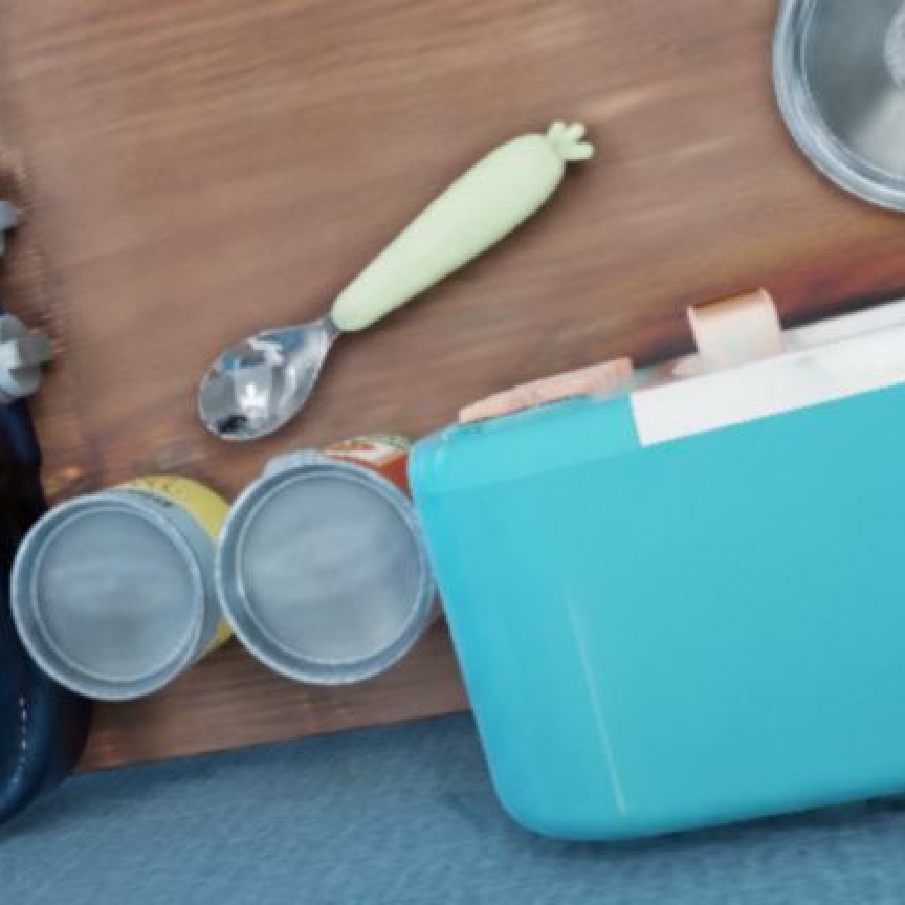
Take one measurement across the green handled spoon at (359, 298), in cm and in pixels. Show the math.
Real size ~ 15.2 cm
Opposite edges: (208, 427), (565, 124)
Size in pixels = sqrt((565 - 208)**2 + (427 - 124)**2) = 468 px
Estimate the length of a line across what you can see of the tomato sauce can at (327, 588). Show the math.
Real size ~ 6.9 cm
Opposite edges: (306, 448), (342, 684)
Size in pixels = sqrt((342 - 306)**2 + (684 - 448)**2) = 239 px
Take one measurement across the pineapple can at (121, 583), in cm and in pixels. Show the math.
Real size ~ 6.8 cm
Opposite edges: (118, 486), (125, 699)
Size in pixels = sqrt((125 - 118)**2 + (699 - 486)**2) = 213 px
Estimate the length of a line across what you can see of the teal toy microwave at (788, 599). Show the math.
Real size ~ 12.2 cm
Opposite edges: (748, 291), (817, 812)
Size in pixels = sqrt((817 - 748)**2 + (812 - 291)**2) = 526 px
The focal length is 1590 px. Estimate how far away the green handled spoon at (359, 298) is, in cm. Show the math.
Distance = focal length * real size / size in pixels = 1590 * 15.2 / 468 = 51.6 cm
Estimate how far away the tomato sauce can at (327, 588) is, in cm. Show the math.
Distance = focal length * real size / size in pixels = 1590 * 6.9 / 239 = 45.9 cm
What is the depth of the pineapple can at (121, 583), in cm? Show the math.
Distance = focal length * real size / size in pixels = 1590 * 6.8 / 213 = 50.8 cm
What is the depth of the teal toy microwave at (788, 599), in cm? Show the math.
Distance = focal length * real size / size in pixels = 1590 * 12.2 / 526 = 36.9 cm
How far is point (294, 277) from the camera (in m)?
0.54
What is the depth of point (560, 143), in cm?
49.5
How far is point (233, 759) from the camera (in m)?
0.60
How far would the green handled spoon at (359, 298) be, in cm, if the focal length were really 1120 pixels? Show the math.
Distance = focal length * real size / size in pixels = 1120 * 15.2 / 468 = 36.4 cm
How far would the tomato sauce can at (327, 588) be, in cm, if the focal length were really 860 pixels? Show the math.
Distance = focal length * real size / size in pixels = 860 * 6.9 / 239 = 24.8 cm
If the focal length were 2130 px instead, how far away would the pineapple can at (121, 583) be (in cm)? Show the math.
Distance = focal length * real size / size in pixels = 2130 * 6.8 / 213 = 68.0 cm
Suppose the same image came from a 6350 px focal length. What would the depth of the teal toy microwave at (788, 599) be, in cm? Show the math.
Distance = focal length * real size / size in pixels = 6350 * 12.2 / 526 = 147.3 cm
